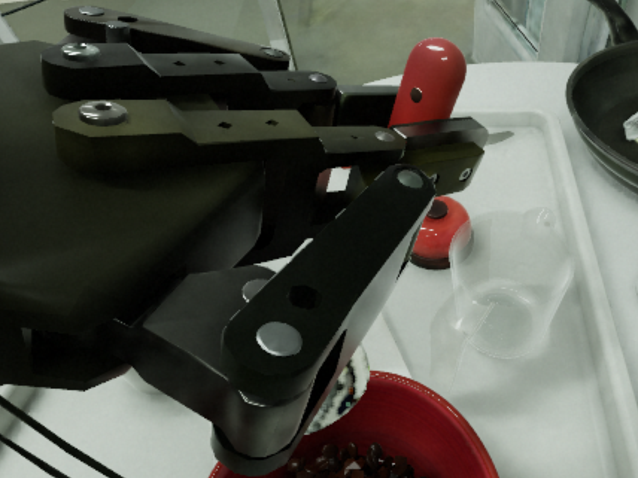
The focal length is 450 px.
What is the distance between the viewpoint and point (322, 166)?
0.318 feet

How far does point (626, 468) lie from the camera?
25.4 cm

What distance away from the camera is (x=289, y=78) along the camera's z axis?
4.89 inches

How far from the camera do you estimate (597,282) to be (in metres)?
0.321

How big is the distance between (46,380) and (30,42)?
7.9 cm

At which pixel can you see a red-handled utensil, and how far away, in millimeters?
(430, 90), 120 millimeters

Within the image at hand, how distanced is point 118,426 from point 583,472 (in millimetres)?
321

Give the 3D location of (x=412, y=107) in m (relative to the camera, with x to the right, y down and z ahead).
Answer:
(0.028, -0.040, 0.127)

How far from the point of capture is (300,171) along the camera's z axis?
0.095 metres

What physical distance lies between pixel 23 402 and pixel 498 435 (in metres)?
0.349

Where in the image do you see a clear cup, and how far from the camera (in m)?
(500, 310), 0.271 m

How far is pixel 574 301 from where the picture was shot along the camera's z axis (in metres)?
0.342

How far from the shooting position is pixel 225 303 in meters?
0.071

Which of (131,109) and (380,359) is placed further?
(380,359)

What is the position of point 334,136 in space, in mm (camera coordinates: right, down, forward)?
(4, -24, 102)

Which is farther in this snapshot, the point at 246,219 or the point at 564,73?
the point at 564,73

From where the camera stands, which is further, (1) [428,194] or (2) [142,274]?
(1) [428,194]

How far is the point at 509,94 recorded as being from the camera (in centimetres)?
55.5

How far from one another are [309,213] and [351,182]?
0.015 m
